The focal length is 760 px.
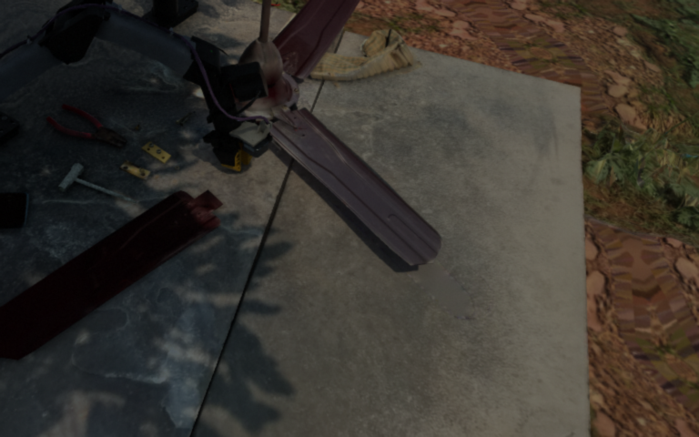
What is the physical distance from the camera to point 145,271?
1.439 m

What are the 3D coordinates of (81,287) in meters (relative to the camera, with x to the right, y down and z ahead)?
(-0.489, 0.125, 1.395)

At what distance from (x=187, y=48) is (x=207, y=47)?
0.052 meters

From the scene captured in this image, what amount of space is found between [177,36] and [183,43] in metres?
0.018

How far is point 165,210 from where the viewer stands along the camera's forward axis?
1.547 m

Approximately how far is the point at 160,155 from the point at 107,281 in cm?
34.9

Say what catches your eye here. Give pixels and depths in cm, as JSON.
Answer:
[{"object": "pliers", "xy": [115, 137], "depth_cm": 165.7}, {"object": "checked cloth", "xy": [392, 55], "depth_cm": 194.7}, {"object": "loose maroon fan blade", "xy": [99, 276], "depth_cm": 141.7}]

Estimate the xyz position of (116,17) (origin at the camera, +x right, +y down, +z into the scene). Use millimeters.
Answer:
(-418, -361, 1374)

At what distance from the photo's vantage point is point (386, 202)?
1574 millimetres

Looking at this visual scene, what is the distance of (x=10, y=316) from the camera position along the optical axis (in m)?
1.332

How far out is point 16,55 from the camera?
4.664 ft

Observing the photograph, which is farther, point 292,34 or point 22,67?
point 292,34

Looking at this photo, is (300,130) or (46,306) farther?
(300,130)

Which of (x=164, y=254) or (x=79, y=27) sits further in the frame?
(x=164, y=254)

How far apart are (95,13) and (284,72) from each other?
22.80 inches

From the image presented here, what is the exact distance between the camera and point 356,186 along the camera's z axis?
1.600 m

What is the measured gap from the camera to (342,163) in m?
1.644

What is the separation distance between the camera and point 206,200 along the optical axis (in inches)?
62.01
